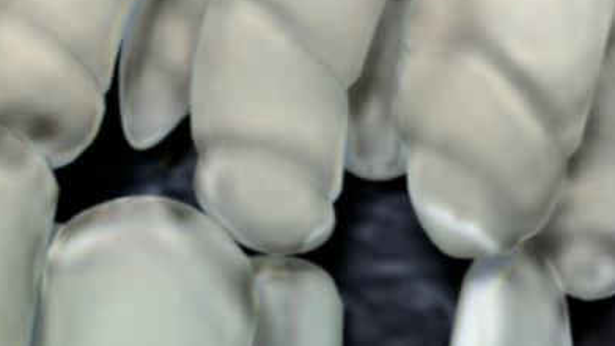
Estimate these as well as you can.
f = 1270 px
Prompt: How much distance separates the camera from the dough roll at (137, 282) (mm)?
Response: Roughly 140 mm.

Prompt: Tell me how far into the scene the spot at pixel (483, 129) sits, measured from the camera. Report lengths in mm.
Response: Roughly 149 mm.

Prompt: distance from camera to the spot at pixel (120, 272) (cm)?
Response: Roughly 14.0 cm.

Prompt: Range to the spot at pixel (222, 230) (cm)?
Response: Roughly 14.9 cm.

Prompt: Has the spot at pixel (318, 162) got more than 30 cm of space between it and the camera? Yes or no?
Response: No.

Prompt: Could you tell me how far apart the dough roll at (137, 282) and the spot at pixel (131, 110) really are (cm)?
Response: Roughly 3.8 cm.

